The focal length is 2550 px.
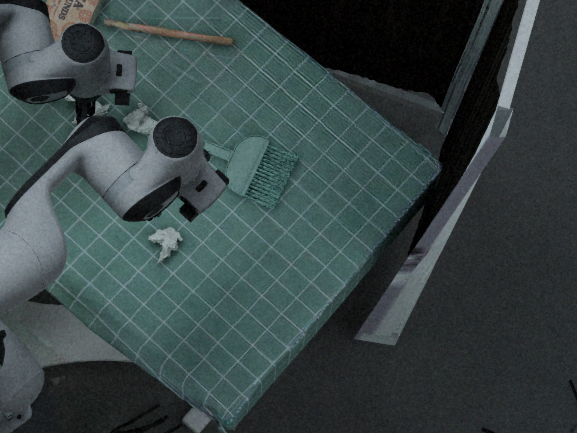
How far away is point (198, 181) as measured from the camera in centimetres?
403.4

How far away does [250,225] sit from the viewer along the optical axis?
4.532 m

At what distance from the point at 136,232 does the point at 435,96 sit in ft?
3.085

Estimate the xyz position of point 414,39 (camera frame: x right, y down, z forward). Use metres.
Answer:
(0.243, -0.341, 4.915)

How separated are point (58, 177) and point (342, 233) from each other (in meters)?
0.799

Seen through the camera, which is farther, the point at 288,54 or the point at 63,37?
the point at 288,54

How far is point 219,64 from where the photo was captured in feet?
15.102

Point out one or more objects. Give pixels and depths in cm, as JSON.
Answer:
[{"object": "crumpled tissue", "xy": [141, 126], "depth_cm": 454.1}, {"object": "wooden stick", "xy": [171, 34], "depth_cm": 459.9}, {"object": "green brush", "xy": [254, 147], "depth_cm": 456.2}]

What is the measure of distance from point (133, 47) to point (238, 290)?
1.597 feet

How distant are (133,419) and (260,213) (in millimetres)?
785

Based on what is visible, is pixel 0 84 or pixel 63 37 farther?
pixel 0 84

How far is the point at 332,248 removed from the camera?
452.9cm

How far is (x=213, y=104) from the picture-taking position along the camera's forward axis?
4.583 m

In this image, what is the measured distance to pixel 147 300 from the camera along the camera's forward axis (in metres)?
4.490

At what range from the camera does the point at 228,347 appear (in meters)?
4.478

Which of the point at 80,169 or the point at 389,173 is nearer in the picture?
the point at 80,169

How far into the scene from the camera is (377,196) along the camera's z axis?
4556mm

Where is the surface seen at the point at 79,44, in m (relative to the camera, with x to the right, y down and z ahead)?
(-0.342, -0.281, 4.164)
